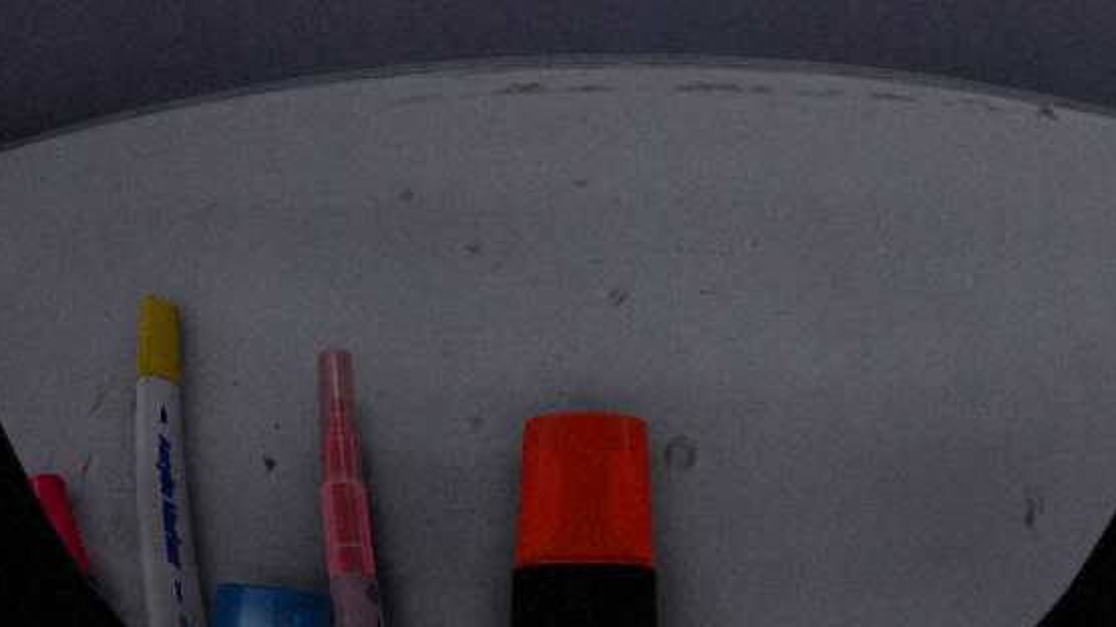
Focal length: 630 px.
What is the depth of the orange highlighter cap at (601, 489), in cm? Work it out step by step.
Physical size: about 2.6 cm
Opposite edges: (519, 488), (651, 490)
Size in pixels = sqrt((651 - 519)^2 + (490 - 488)^2) = 132 px
Distance = focal length * physical size / size in pixels = 630 * 2.6 / 132 = 12.4 cm
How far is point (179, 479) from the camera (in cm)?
12.7
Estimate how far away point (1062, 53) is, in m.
0.25
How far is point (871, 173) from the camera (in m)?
0.19
